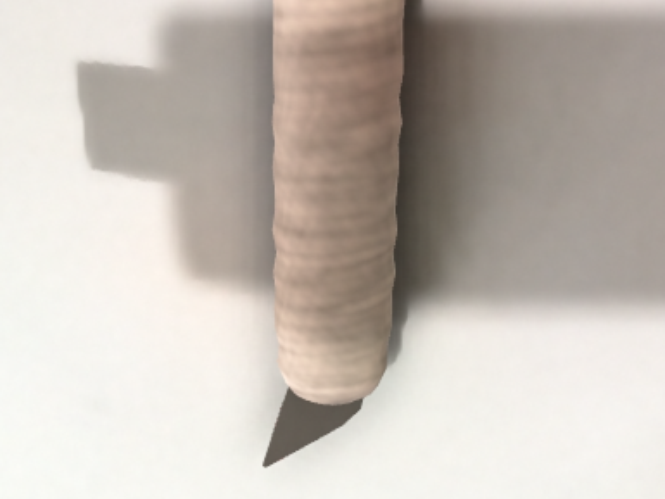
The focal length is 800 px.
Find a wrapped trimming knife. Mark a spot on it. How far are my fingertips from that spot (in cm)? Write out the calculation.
Where the fingertips would meet: pixel (333, 195), depth ≈ 8.7 cm
Wrapped trimming knife: pixel (358, 26), depth ≈ 10.2 cm
Ahead = object depth - fingertip depth = 10.2 - 8.7 = 1.5 cm
Right of the fingertips ≈ 0.4 cm
Down from the fingertips ≈ -2.3 cm
Total distance = √(ahead² + right² + down²) = √(1.5² + 0.4² + (-2.3)²) = 2.8 cm
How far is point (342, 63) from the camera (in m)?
0.10
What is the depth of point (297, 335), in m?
0.12
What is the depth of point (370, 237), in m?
0.12
